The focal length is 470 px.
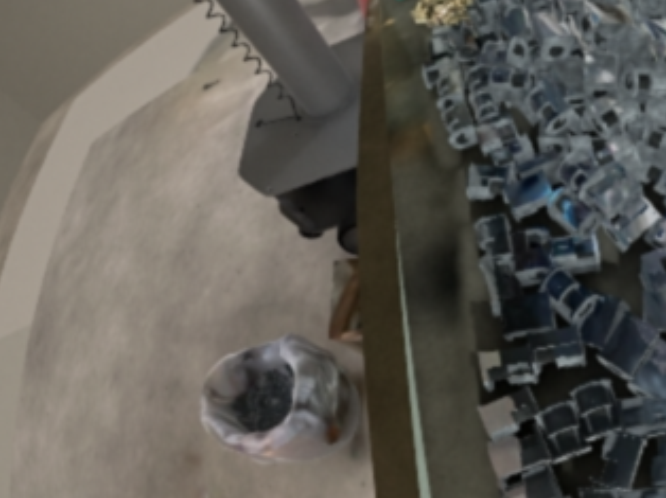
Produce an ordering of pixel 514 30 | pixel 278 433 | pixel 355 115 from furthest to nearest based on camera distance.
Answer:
pixel 355 115, pixel 278 433, pixel 514 30

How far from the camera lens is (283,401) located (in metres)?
1.19

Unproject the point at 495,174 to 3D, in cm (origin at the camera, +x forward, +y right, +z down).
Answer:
(37.8, 13.6, -6.5)

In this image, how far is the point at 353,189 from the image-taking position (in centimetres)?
138.3

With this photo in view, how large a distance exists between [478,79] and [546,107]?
0.384ft

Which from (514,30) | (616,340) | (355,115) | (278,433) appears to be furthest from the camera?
(355,115)

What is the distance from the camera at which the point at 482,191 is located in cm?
38.8

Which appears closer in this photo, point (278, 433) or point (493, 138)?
point (493, 138)

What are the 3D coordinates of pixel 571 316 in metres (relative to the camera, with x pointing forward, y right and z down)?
(0.294, 0.165, 0.047)

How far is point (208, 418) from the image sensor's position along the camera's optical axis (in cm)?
114.9

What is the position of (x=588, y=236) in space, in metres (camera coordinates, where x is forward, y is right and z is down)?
(0.324, 0.196, -0.012)

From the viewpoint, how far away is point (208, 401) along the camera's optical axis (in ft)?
3.90

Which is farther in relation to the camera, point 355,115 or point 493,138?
point 355,115

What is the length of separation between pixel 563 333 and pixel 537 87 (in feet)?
0.68

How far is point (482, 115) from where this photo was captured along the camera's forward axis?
41.7 centimetres

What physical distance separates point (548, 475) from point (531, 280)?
150mm

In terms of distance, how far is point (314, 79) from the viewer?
116.1 cm

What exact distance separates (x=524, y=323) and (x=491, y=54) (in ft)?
0.80

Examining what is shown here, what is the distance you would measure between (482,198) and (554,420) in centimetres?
20.3

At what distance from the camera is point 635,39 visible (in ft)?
0.99

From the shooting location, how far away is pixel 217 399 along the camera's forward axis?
3.953ft

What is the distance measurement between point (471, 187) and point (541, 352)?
0.16 m

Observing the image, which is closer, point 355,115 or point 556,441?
point 556,441
